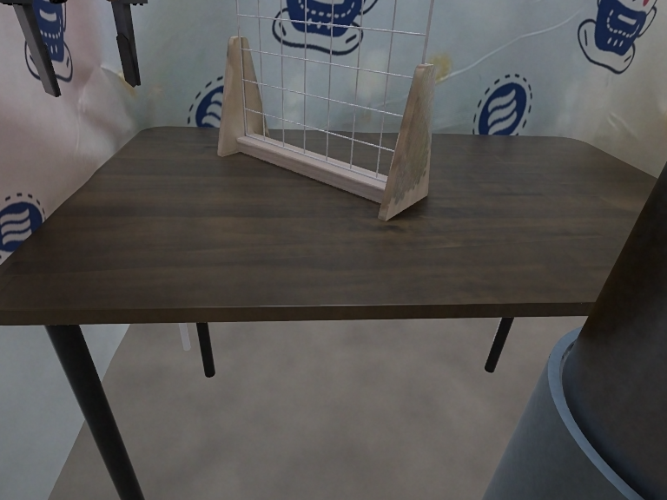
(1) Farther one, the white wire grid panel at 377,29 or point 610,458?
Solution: The white wire grid panel at 377,29.
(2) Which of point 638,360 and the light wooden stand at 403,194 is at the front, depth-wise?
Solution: Point 638,360.
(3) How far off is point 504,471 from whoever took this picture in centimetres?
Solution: 32 centimetres.
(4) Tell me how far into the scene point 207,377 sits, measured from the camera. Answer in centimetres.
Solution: 124 centimetres.
